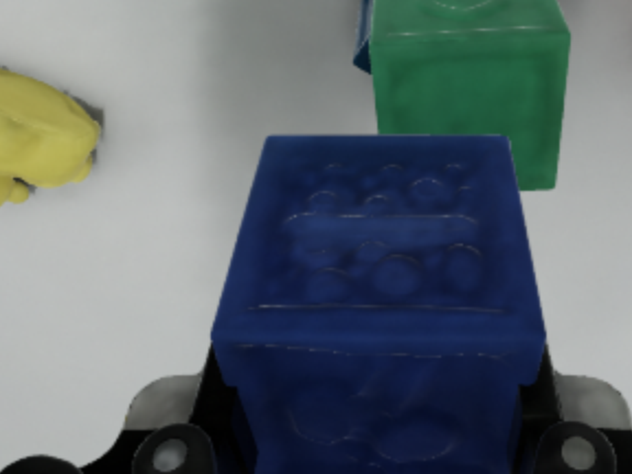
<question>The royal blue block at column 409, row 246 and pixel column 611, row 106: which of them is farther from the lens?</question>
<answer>pixel column 611, row 106</answer>
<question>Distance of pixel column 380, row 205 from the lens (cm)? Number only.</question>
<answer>12.8</answer>
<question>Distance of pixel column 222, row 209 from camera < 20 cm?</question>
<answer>Nope.</answer>
